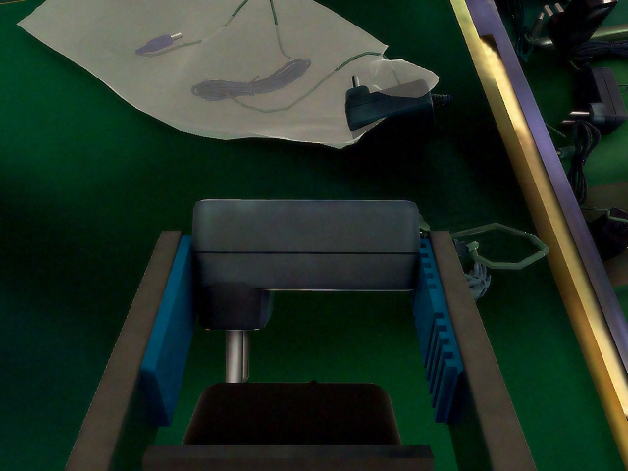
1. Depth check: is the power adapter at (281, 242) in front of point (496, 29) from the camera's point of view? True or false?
true
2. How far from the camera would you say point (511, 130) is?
approx. 17.4in
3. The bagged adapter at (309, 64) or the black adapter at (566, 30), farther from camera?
the black adapter
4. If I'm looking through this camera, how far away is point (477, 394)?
approx. 4.3in
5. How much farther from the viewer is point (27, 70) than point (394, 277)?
approx. 12.4in
